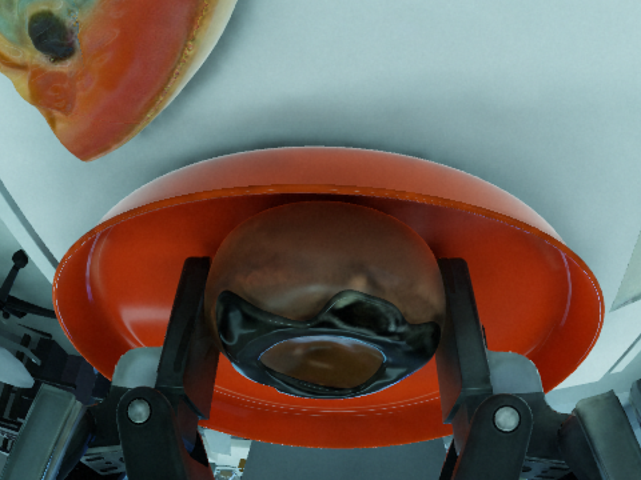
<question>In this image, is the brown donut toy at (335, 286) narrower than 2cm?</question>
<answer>no</answer>
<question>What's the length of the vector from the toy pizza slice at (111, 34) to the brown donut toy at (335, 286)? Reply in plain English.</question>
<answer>Around 6.0cm, point to point.</answer>
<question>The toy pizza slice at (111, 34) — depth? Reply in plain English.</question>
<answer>Roughly 5.9cm.</answer>
